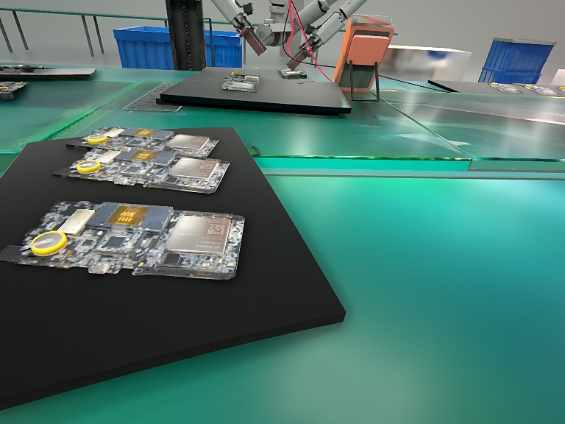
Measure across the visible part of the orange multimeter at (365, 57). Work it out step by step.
True size: about 9.9 cm
Opposite edges: (340, 52), (381, 61)
Size in pixels = sqrt((381 - 340)^2 + (61 - 52)^2) = 42 px
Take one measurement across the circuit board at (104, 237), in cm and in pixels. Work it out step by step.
True size: about 15.4 cm
Opposite edges: (27, 232), (239, 247)
Size in pixels = sqrt((239 - 27)^2 + (247 - 232)^2) = 213 px
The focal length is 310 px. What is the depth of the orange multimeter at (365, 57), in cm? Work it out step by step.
Depth = focal length * true size / size in pixels = 310 * 9.9 / 42 = 73.1 cm
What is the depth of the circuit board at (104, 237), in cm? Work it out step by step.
Depth = focal length * true size / size in pixels = 310 * 15.4 / 213 = 22.4 cm
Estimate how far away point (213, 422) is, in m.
0.155
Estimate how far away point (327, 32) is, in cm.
93.0
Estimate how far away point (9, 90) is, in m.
0.558
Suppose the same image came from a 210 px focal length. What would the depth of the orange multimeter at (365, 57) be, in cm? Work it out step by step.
Depth = focal length * true size / size in pixels = 210 * 9.9 / 42 = 49.5 cm
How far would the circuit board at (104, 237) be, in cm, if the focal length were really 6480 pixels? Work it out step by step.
Depth = focal length * true size / size in pixels = 6480 * 15.4 / 213 = 468.5 cm
